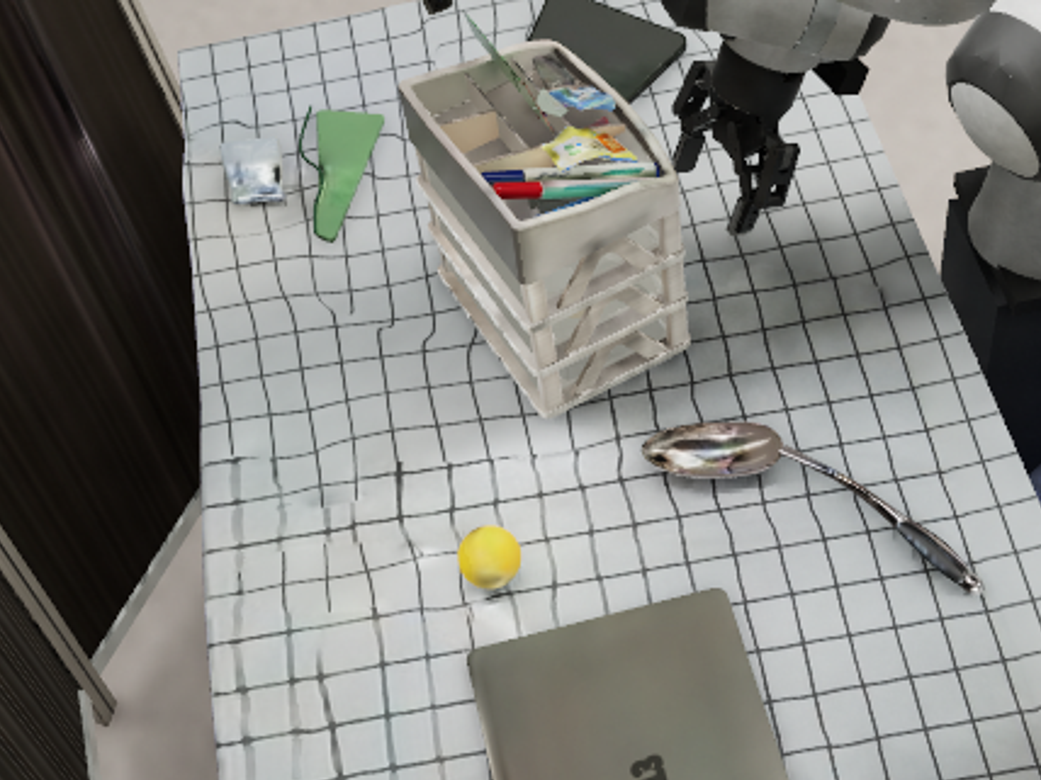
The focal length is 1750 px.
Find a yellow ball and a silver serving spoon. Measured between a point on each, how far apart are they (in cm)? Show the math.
Yellow ball: at (492, 564), depth ≈ 143.2 cm
Silver serving spoon: at (696, 460), depth ≈ 152.3 cm
Difference in the image plane ≈ 19.3 cm
Depth difference = 152.3 - 143.2 = 9.1 cm
Total distance = √(difference in the image plane² + depth difference²) = √(19.3² + 9.1²) = 21.3 cm
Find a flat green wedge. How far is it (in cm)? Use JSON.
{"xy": [341, 166], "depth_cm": 175.9}
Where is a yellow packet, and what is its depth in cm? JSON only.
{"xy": [582, 149], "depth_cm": 143.8}
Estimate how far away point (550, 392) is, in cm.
154.2
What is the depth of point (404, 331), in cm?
163.9
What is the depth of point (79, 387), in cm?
202.8
